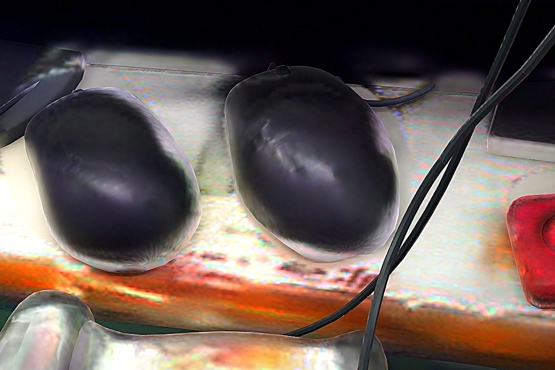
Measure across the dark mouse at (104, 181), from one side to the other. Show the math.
True span ≈ 6.0 cm
Opposite edges: (41, 203), (185, 155)
Span in pixels = √((185 − 41)² + (203 − 155)²) = 152 px
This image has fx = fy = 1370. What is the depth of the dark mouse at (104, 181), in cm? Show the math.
Depth = focal length × true span / span in pixels = 1370 × 6.0 / 152 = 54.1 cm
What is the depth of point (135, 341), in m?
0.474
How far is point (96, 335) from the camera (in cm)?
47.2
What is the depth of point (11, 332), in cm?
46.1
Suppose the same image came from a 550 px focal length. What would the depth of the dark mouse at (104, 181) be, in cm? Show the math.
Depth = focal length × true span / span in pixels = 550 × 6.0 / 152 = 21.7 cm
